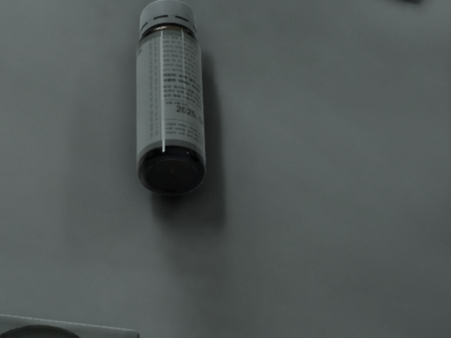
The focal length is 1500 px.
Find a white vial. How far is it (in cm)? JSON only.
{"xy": [169, 92], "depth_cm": 52.6}
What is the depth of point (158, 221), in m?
0.52
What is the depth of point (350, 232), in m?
0.52
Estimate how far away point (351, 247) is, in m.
0.51
